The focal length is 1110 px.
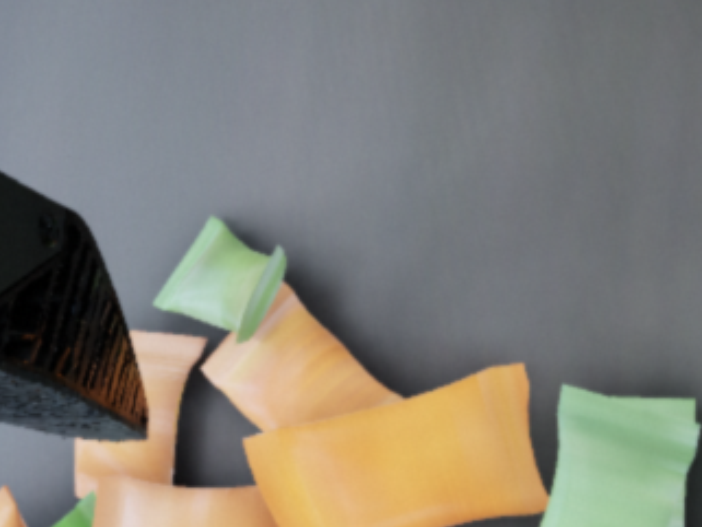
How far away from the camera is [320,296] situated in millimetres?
246

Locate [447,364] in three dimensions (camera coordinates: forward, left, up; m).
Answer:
(0.230, -0.020, -0.021)

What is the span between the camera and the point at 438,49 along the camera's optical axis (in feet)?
0.817

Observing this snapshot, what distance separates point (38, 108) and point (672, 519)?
18.8 centimetres

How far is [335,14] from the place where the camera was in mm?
263

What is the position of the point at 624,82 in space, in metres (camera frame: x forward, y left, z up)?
(0.229, -0.056, 0.037)

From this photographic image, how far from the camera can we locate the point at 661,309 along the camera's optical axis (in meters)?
0.214

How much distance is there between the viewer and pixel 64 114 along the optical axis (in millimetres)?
289

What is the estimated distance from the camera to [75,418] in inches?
6.98

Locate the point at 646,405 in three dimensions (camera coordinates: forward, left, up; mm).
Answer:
(206, -56, -27)

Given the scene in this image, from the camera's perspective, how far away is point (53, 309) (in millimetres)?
160

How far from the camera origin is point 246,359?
23.9 centimetres

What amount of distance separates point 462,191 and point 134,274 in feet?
0.270

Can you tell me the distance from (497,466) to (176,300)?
8.3 centimetres

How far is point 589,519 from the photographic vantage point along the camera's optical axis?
18.8 cm
